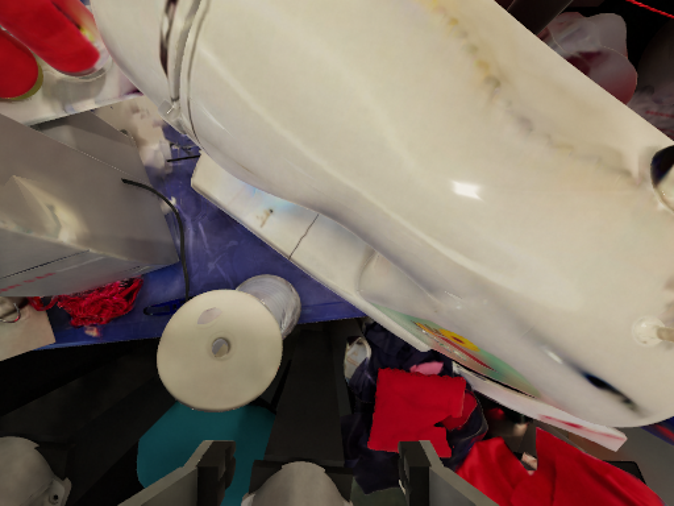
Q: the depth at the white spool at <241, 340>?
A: approximately 23.5 centimeters
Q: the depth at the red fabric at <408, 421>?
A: approximately 62.2 centimeters
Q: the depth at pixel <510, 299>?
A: approximately 12.2 centimeters
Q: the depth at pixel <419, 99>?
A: approximately 11.1 centimeters
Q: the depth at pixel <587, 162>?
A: approximately 11.2 centimeters
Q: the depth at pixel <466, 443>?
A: approximately 69.1 centimeters
